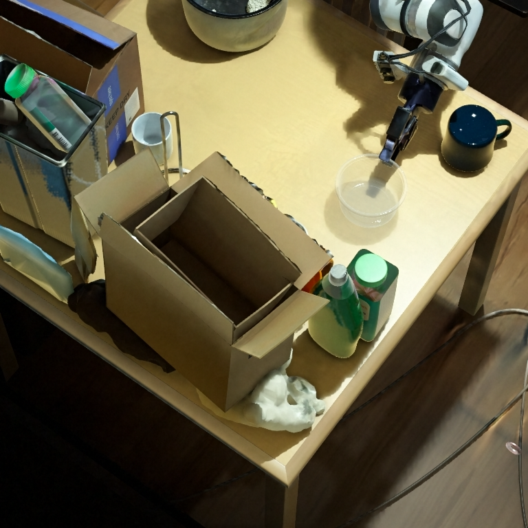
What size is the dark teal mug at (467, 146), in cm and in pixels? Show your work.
True size: about 13.1 cm
Edge pixels: (456, 169), (487, 110)
Size in pixels = sqrt((487 - 456)^2 + (169 - 110)^2) = 67 px
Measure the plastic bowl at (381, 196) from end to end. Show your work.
True size: about 14.1 cm
Edge pixels: (343, 215), (395, 162)
Size in pixels = sqrt((395 - 343)^2 + (215 - 162)^2) = 74 px
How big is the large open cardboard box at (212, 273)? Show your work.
True size: about 43.4 cm
Edge pixels: (104, 175), (292, 345)
Size in pixels = sqrt((292 - 104)^2 + (345 - 175)^2) = 253 px
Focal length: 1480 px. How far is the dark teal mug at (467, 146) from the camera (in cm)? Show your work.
Distance from the camera = focal length * true size / size in pixels = 1480 * 13.1 / 67 = 289.4 cm
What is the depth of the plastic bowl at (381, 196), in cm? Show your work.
Distance from the camera = focal length * true size / size in pixels = 1480 * 14.1 / 74 = 282.0 cm
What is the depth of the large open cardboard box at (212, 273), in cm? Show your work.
Distance from the camera = focal length * true size / size in pixels = 1480 * 43.4 / 253 = 253.9 cm
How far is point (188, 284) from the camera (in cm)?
235.2
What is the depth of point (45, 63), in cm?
265.4
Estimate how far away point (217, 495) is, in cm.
343.2
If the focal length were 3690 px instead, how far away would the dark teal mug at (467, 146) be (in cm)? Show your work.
Distance from the camera = focal length * true size / size in pixels = 3690 * 13.1 / 67 = 721.5 cm
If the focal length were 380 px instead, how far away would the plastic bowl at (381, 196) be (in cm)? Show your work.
Distance from the camera = focal length * true size / size in pixels = 380 * 14.1 / 74 = 72.4 cm
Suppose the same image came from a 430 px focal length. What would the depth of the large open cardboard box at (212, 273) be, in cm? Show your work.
Distance from the camera = focal length * true size / size in pixels = 430 * 43.4 / 253 = 73.8 cm
